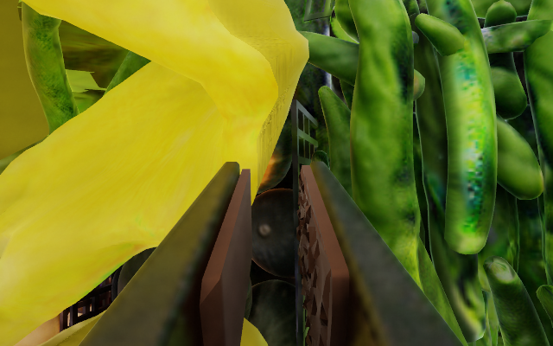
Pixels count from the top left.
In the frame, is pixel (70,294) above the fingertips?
Nope.
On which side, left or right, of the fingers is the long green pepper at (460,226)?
Looks like right.
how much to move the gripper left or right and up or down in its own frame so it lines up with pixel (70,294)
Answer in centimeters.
To center pixel (70,294) on the tool axis, the gripper moves 7.5 cm to the left and 4.3 cm down.
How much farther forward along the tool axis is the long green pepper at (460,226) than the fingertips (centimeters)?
Close to 8.7 cm.
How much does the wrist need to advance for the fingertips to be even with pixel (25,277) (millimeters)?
Roughly 11 mm ahead of the tips.
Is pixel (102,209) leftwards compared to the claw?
yep
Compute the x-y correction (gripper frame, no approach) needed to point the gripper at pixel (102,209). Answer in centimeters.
Shift 6.6 cm to the left and 1.5 cm down.
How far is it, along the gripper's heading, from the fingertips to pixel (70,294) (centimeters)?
About 2.3 cm along the axis.
